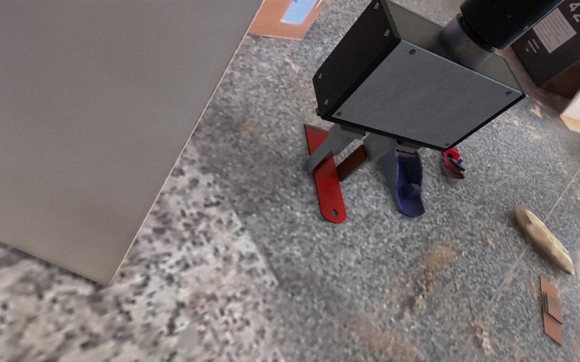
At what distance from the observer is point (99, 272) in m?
0.241

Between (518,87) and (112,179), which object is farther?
(518,87)

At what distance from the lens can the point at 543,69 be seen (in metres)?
0.924

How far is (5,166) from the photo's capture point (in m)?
0.187

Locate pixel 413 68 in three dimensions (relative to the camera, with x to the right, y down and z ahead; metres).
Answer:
(0.083, -0.076, 0.264)

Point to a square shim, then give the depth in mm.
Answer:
[556, 311], 491 mm

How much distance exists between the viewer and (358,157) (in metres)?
0.390

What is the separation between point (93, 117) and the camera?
0.158 meters

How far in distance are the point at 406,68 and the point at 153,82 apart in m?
0.181

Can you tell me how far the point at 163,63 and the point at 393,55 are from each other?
0.164m

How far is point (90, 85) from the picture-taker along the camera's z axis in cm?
14.8

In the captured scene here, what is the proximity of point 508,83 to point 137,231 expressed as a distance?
0.929 feet

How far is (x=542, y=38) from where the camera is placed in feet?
3.036

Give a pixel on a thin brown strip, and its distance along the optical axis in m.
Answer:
(552,329), 0.475 m

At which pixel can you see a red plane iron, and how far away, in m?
(324, 180), 0.402 m

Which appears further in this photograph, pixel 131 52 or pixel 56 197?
pixel 56 197

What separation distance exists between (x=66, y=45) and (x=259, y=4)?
0.072 m

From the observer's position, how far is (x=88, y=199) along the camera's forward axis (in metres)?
0.194

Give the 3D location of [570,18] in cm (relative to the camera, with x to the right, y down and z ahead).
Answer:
(62.7, -36.4, 87.9)

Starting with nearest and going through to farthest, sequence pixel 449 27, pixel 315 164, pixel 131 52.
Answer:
pixel 131 52 < pixel 449 27 < pixel 315 164
